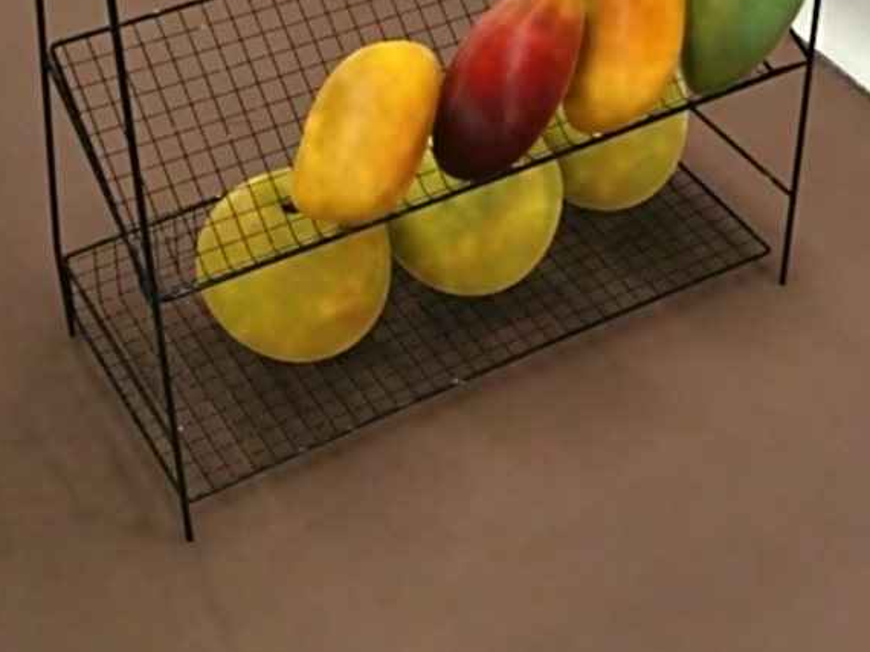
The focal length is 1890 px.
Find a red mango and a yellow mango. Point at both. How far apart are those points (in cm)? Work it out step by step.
Red mango: pixel (515, 80), depth ~ 98.4 cm
Yellow mango: pixel (365, 153), depth ~ 95.0 cm
Difference in the image plane ~ 8.4 cm
Depth difference = 98.4 - 95.0 = 3.4 cm
Total distance = sqrt(difference in the image plane**2 + depth difference**2) = sqrt(8.4**2 + 3.4**2) = 9.1 cm
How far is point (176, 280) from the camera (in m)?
1.17
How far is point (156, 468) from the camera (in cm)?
105.0
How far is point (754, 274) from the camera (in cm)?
117.6
